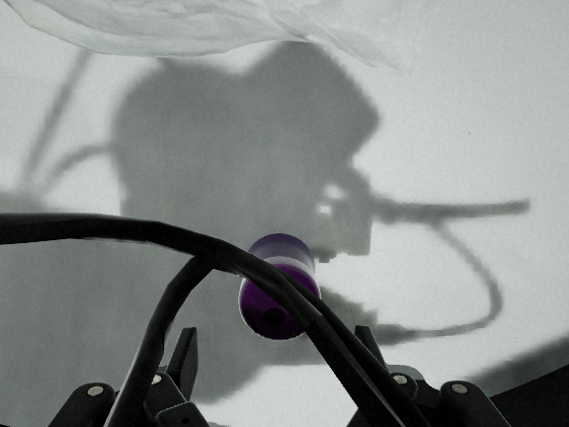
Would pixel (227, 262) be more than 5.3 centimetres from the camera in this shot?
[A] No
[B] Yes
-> [B] Yes
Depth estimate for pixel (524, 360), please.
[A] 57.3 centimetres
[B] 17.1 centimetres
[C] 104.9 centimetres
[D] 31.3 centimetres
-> [D] 31.3 centimetres
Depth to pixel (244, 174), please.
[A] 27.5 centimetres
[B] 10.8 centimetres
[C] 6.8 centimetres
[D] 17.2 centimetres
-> [A] 27.5 centimetres
